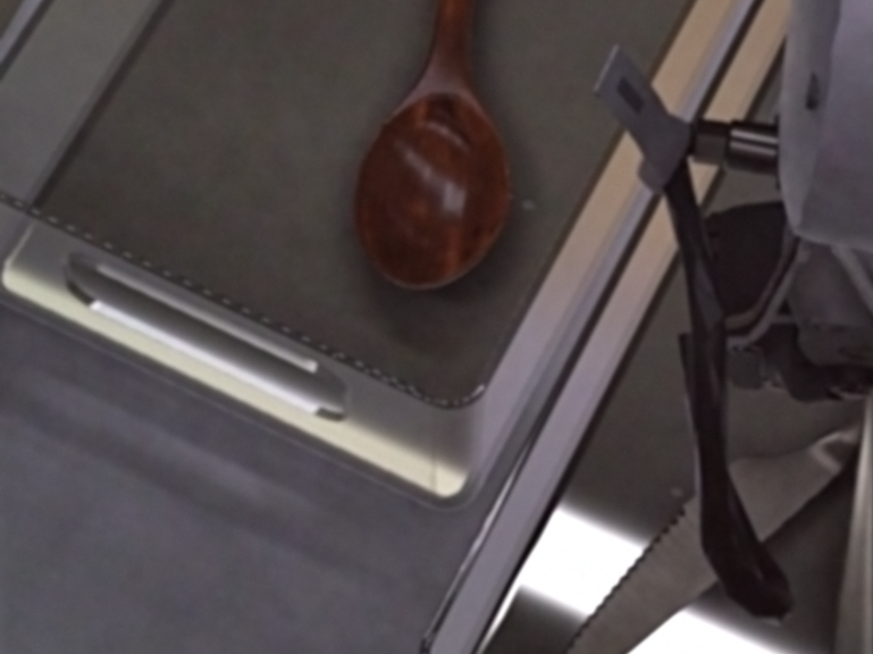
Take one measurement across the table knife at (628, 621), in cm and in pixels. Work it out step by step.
Actual size ≈ 1.6 cm
Edge pixels: (602, 597), (647, 639)
Apparent size = √((647 - 602)² + (639 - 597)²) = 62 px
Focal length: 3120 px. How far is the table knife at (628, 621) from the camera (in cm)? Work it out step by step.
Distance = focal length · actual size / apparent size = 3120 · 1.6 / 62 = 80.5 cm
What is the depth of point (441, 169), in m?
0.878
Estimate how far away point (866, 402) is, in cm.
84.4
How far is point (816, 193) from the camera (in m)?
0.457
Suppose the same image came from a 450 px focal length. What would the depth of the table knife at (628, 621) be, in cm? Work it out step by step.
Distance = focal length · actual size / apparent size = 450 · 1.6 / 62 = 11.6 cm
